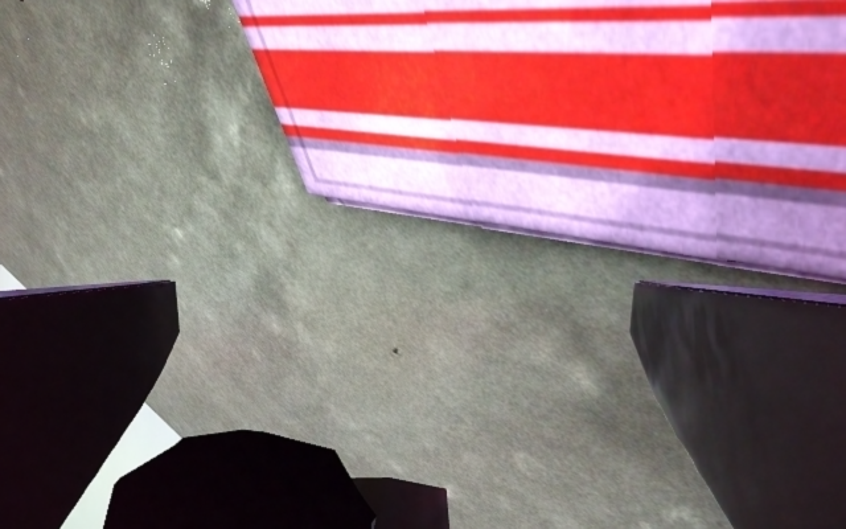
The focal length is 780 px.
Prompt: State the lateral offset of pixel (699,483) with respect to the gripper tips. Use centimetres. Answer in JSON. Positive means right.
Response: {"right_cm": 9.7}

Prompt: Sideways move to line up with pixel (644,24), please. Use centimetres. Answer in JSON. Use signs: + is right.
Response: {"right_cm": 5.1}

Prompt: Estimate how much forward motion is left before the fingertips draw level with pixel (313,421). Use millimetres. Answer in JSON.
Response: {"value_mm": 227}

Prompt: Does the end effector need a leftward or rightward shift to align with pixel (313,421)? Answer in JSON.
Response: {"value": "left"}

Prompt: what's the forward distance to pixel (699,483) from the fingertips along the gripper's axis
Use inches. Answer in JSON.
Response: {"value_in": 3.7}

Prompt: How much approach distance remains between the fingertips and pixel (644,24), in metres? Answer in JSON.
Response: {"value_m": 0.046}

